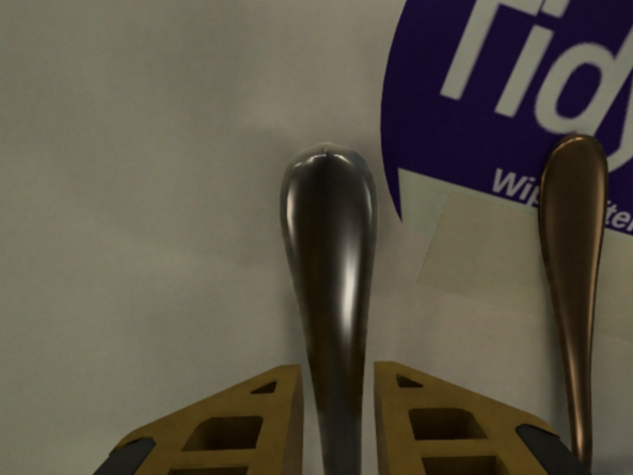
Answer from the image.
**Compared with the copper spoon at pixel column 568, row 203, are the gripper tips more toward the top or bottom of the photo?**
Bottom

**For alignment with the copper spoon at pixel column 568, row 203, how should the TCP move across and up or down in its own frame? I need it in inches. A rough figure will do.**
right by 2 / up by 1

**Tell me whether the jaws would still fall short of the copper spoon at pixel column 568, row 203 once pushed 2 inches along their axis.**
No

